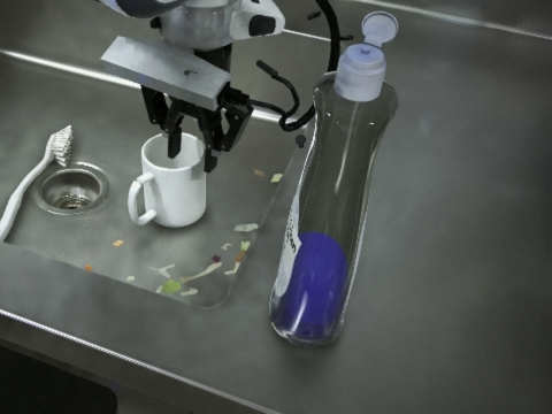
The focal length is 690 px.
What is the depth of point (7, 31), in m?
1.22
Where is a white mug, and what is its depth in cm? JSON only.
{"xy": [162, 193], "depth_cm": 89.4}
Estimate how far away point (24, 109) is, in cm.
112.9
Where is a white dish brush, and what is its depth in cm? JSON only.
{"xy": [60, 152], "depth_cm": 103.8}
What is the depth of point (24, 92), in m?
1.16
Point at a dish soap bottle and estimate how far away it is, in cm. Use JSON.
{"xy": [332, 193], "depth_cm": 47.0}
